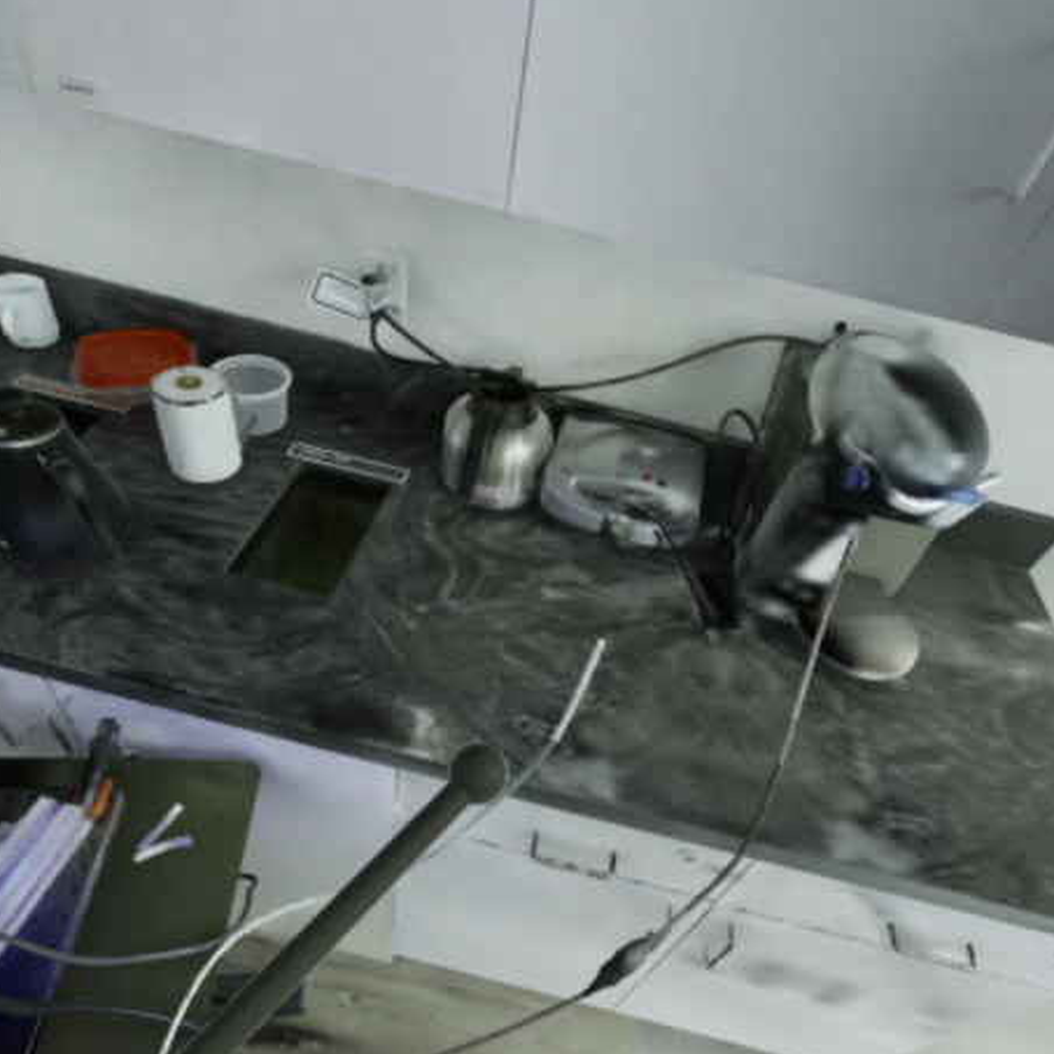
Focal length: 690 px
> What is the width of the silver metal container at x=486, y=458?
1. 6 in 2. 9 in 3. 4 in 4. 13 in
1.
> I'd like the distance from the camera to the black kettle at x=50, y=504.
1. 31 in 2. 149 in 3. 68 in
1.
